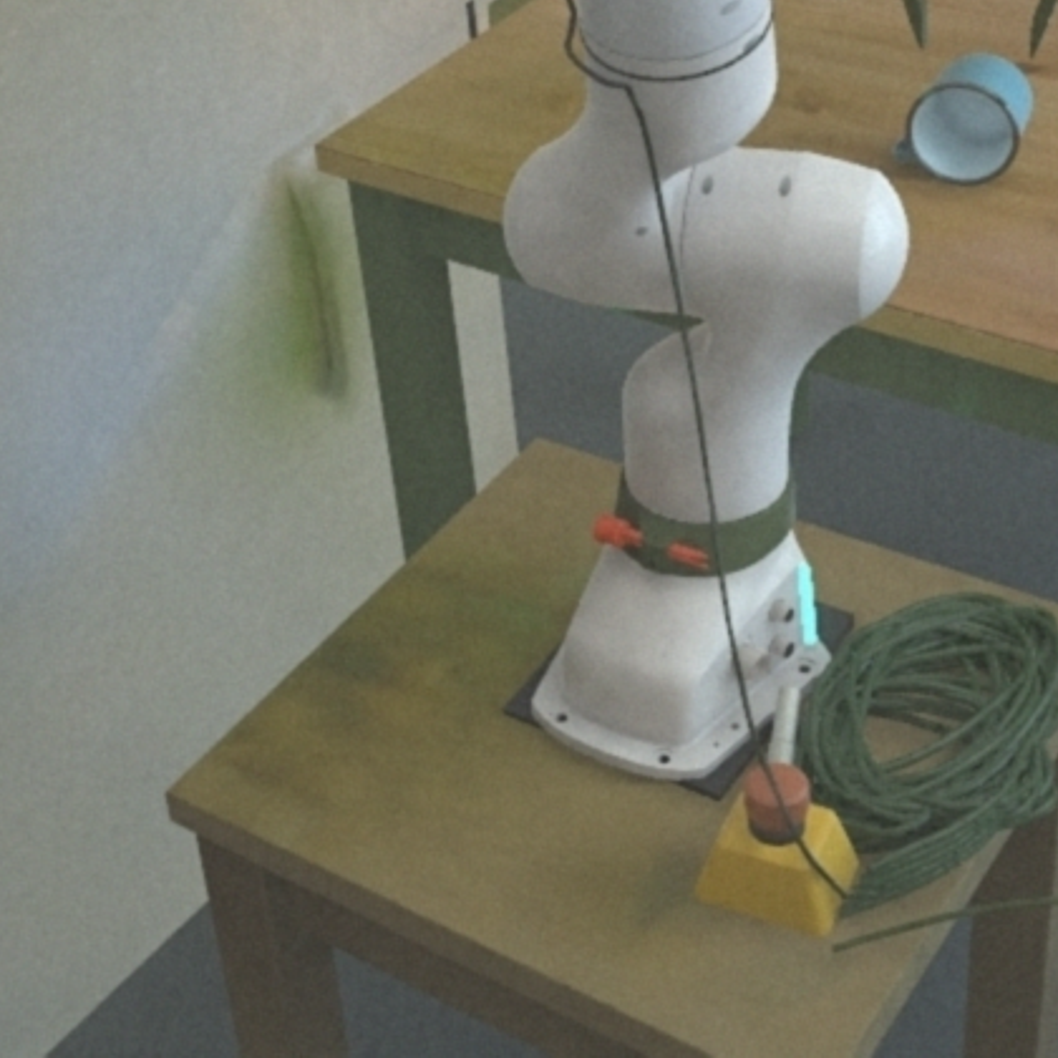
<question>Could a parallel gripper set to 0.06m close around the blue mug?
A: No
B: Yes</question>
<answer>A</answer>
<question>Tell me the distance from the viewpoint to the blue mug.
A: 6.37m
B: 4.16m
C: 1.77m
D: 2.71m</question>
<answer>C</answer>
